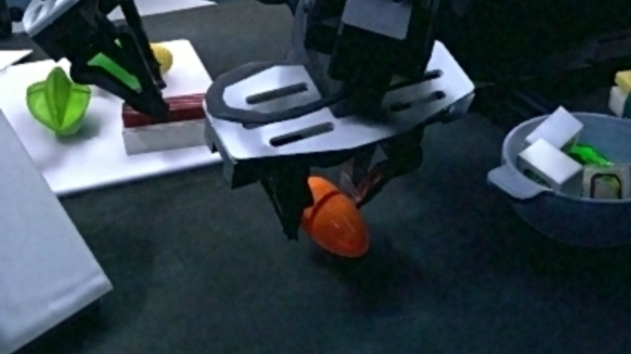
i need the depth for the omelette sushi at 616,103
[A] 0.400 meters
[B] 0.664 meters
B
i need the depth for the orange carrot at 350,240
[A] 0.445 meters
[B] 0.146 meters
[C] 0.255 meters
A
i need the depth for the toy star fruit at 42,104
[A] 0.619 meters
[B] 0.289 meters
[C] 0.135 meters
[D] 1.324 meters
A
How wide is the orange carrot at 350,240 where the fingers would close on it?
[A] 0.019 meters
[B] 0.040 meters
B
